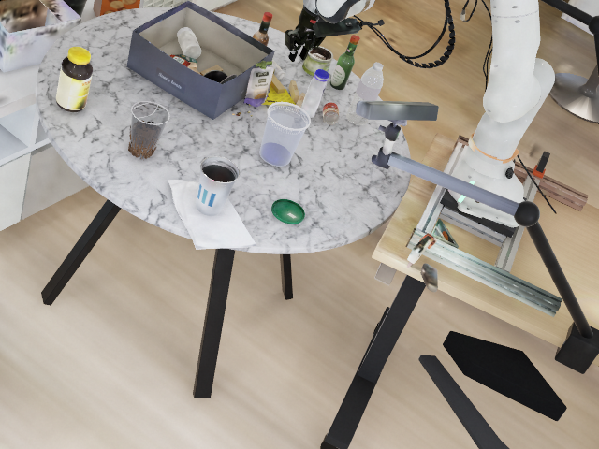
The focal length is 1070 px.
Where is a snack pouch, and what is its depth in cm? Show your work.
Position in the image: (254, 90)
Edge pixels: (253, 106), (262, 69)
Span in the image = sqrt((262 - 253)**2 + (106 - 69)**2) = 38 px
True span ~ 11.0 cm
Distance from the camera = focal length * true span / span in the image = 1070 * 11.0 / 38 = 309.7 cm
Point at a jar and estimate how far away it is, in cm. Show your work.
Position in the image: (68, 91)
Edge pixels: (59, 82), (89, 88)
Span in the image = sqrt((89 - 59)**2 + (88 - 82)**2) = 31 px
True span ~ 7.7 cm
Distance from the camera = focal length * true span / span in the image = 1070 * 7.7 / 31 = 265.8 cm
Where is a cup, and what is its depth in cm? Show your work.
Position in the image: (213, 169)
Edge pixels: (213, 216), (221, 157)
Span in the image = sqrt((221 - 213)**2 + (216 - 157)**2) = 60 px
True span ~ 14.4 cm
Distance from the camera = focal length * true span / span in the image = 1070 * 14.4 / 60 = 256.8 cm
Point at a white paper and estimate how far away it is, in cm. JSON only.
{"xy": [218, 233], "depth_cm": 255.2}
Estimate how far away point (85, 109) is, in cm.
276.1
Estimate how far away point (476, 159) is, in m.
2.684
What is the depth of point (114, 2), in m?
3.268
